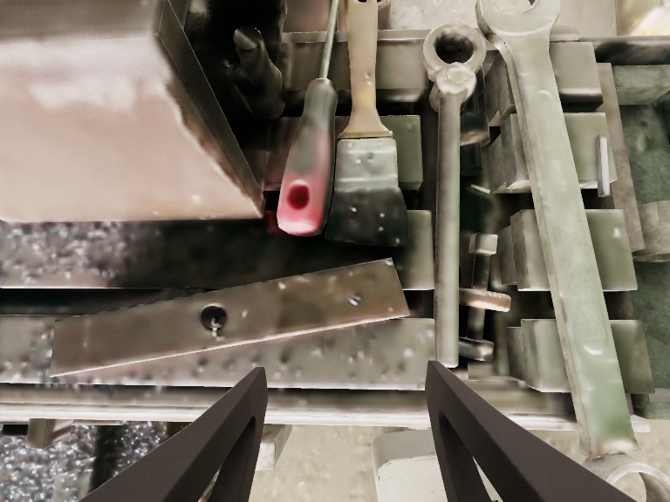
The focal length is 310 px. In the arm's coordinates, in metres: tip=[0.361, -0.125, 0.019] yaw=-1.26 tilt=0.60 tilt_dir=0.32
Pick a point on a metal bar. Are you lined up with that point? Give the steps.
Metal bar: at (365, 288)
Going straight down, the gripper lands at: (346, 354)
Gap right in the picture ≈ 0.010 m
Gap up in the picture ≈ 0.034 m
Picture right, in the arm's axes = (cos(yaw), sin(yaw)) = (cos(-1.26), sin(-1.26)) = (0.306, -0.952)
Picture up, in the arm's axes = (-sin(yaw), cos(yaw)) = (0.952, 0.306)
Move = gap right × picture right + gap up × picture up = 0.010 × (0.306, -0.952) + 0.034 × (0.952, 0.306) = (0.035, 0.001) m
New position = tip + move = (0.361, -0.125) + (0.035, 0.001) = (0.396, -0.124) m
Length of the move = √(0.035² + 0.001²) = 0.035 m
Lined up (within 0.02 m)? 0.035 ≥ 0.02, so no
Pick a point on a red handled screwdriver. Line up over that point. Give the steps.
Red handled screwdriver: at (307, 169)
Going straight down, the gripper lands at: (346, 354)
Gap right in the picture ≈ -0.020 m
Gap up in the picture ≈ 0.096 m
Picture right, in the arm's axes = (cos(yaw), sin(yaw)) = (cos(-1.26), sin(-1.26)) = (0.306, -0.952)
Picture up, in the arm's axes = (-sin(yaw), cos(yaw)) = (0.952, 0.306)
Move = gap right × picture right + gap up × picture up = -0.020 × (0.306, -0.952) + 0.096 × (0.952, 0.306) = (0.085, 0.048) m
New position = tip + move = (0.361, -0.125) + (0.085, 0.048) = (0.446, -0.077) m
Length of the move = √(0.085² + 0.048²) = 0.098 m
Lined up before the move (within 0.02 m)? 0.098 ≥ 0.02, so no
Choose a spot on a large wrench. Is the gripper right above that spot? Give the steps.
Large wrench: at (529, 61)
Going straight down, the gripper lands at: (346, 354)
Gap right in the picture ≈ 0.110 m
Gap up in the picture ≈ 0.168 m
Picture right, in the arm's axes = (cos(yaw), sin(yaw)) = (cos(-1.26), sin(-1.26)) = (0.306, -0.952)
Picture up, in the arm's axes = (-sin(yaw), cos(yaw)) = (0.952, 0.306)
Move = gap right × picture right + gap up × picture up = 0.110 × (0.306, -0.952) + 0.168 × (0.952, 0.306) = (0.194, -0.053) m
New position = tip + move = (0.361, -0.125) + (0.194, -0.053) = (0.555, -0.178) m
Length of the move = √(0.194² + (-0.053)²) = 0.201 m
Lined up (within 0.02 m)? 0.201 ≥ 0.02, so no
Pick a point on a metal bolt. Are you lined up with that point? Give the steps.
Metal bolt: at (484, 347)
Going straight down, the gripper lands at: (346, 354)
Gap right in the picture ≈ 0.076 m
Gap up in the picture ≈ 0.003 m
Picture right, in the arm's axes = (cos(yaw), sin(yaw)) = (cos(-1.26), sin(-1.26)) = (0.306, -0.952)
Picture up, in the arm's axes = (-sin(yaw), cos(yaw)) = (0.952, 0.306)
Move = gap right × picture right + gap up × picture up = 0.076 × (0.306, -0.952) + 0.003 × (0.952, 0.306) = (0.026, -0.071) m
New position = tip + move = (0.361, -0.125) + (0.026, -0.071) = (0.387, -0.196) m
Length of the move = √(0.026² + (-0.071)²) = 0.076 m
Lined up (within 0.02 m)? 0.076 ≥ 0.02, so no
